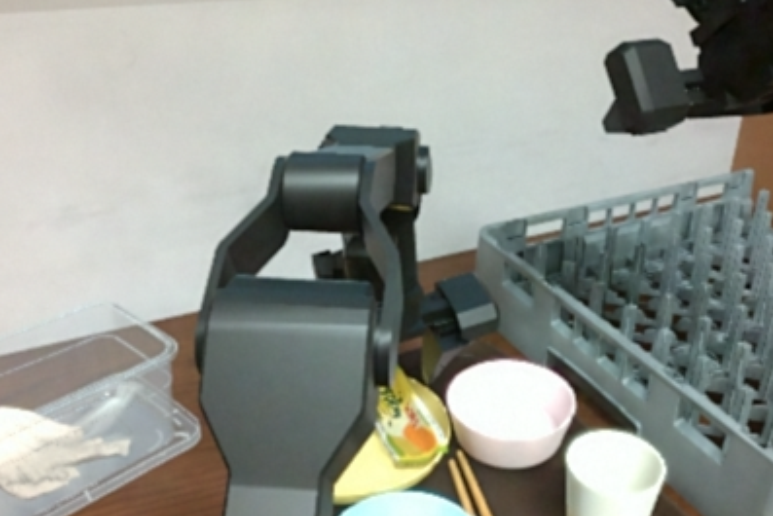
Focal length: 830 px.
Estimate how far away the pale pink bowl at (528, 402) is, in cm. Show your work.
Real size: about 11.7 cm
Opposite edges: (452, 415), (572, 415)
Size in pixels = 572 - 452 = 120 px
Depth = focal length * real size / size in pixels = 830 * 11.7 / 120 = 80.9 cm
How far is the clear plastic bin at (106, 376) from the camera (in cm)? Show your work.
Real size: about 15.7 cm
Opposite edges: (13, 331), (95, 484)
Size in pixels = sqrt((95 - 13)^2 + (484 - 331)^2) = 174 px
Depth = focal length * real size / size in pixels = 830 * 15.7 / 174 = 74.9 cm
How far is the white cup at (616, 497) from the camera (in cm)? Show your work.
Real size: about 6.9 cm
Opposite edges: (566, 497), (655, 497)
Size in pixels = 655 - 566 = 89 px
Depth = focal length * real size / size in pixels = 830 * 6.9 / 89 = 64.3 cm
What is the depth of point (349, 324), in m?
0.34
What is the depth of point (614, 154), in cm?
121.4
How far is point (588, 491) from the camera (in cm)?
62.8
